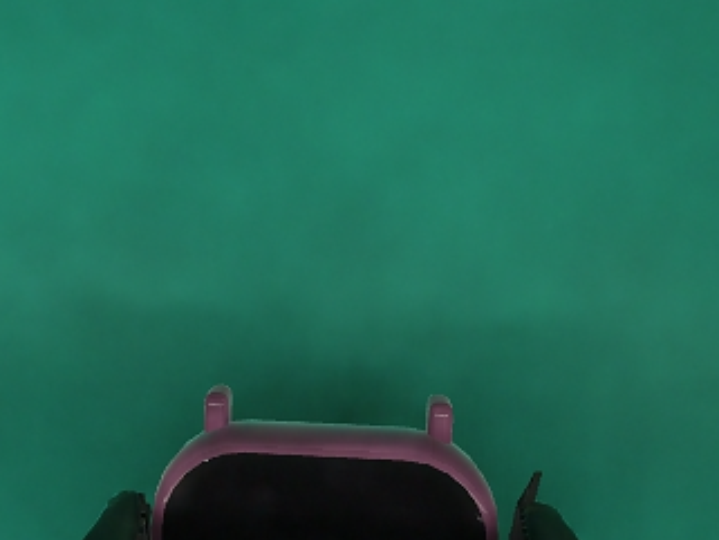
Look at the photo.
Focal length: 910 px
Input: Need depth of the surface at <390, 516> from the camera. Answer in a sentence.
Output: From the viewpoint of this photo, the surface at <390, 516> is 0.094 meters away.
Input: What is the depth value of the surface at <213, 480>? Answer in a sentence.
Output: Measured from the camera, the surface at <213, 480> is 0.094 meters away.
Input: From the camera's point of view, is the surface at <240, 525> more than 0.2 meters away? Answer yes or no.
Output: No.
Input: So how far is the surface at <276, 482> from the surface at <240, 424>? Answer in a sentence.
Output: In the real scene, the surface at <276, 482> and the surface at <240, 424> are separated by 0.008 meters, point to point.
